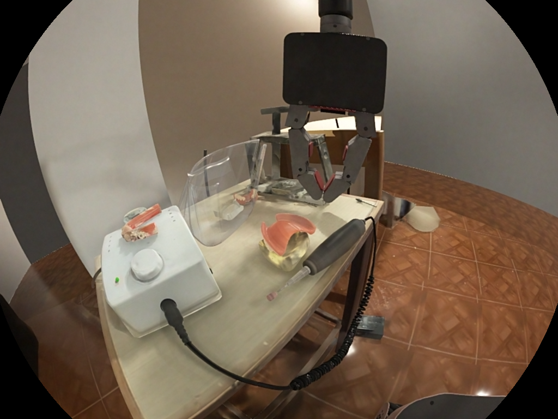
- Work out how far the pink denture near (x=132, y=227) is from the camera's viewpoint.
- About 19.2 centimeters.
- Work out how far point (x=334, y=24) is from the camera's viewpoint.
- About 18.4 centimeters.
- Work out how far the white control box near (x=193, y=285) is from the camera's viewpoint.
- About 18.0 centimeters.
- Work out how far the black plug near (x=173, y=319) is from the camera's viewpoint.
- About 14.7 centimeters.
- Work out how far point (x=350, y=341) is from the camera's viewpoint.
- About 23.2 centimeters.
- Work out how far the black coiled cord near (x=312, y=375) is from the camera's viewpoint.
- About 15.0 centimeters.
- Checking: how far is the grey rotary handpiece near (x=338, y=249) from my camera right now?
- About 22.2 centimeters.
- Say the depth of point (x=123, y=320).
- About 13.8 centimeters.
